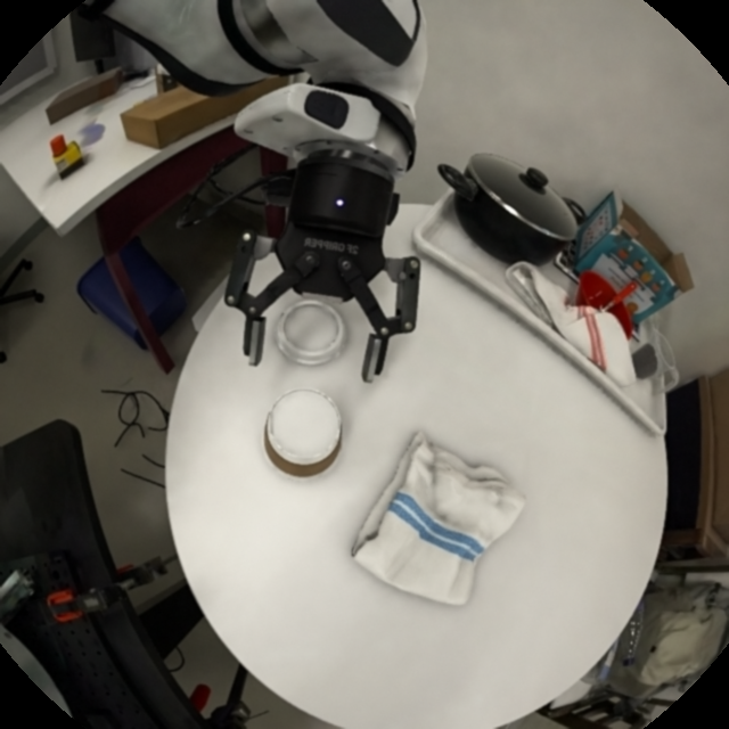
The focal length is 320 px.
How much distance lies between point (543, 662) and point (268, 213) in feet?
5.00

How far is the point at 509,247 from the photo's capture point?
1.542 ft

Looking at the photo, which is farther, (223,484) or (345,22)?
(223,484)

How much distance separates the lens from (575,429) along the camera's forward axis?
0.42 m

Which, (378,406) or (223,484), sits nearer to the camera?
(223,484)

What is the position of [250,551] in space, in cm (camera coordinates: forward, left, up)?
(27.1, 11.8, -19.3)

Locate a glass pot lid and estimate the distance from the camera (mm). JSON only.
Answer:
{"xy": [502, 181], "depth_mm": 437}

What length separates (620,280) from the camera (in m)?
0.52

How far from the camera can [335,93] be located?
0.456 feet

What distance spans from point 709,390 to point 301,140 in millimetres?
1290

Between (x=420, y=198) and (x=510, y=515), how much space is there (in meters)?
0.88

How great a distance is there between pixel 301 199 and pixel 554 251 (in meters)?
0.47

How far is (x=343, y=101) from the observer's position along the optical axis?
5.65 inches

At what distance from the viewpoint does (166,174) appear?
57.2 cm

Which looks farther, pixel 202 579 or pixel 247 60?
pixel 202 579

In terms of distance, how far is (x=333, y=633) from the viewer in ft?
0.82

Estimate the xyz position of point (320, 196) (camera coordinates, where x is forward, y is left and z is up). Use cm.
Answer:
(18.3, 2.8, 10.8)

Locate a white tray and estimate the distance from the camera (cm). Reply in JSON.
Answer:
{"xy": [459, 250], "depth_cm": 50.9}

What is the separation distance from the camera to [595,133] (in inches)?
17.35

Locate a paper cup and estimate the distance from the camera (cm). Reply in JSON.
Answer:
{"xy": [317, 445], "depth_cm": 24.9}

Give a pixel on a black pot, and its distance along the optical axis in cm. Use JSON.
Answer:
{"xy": [472, 209], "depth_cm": 47.3}
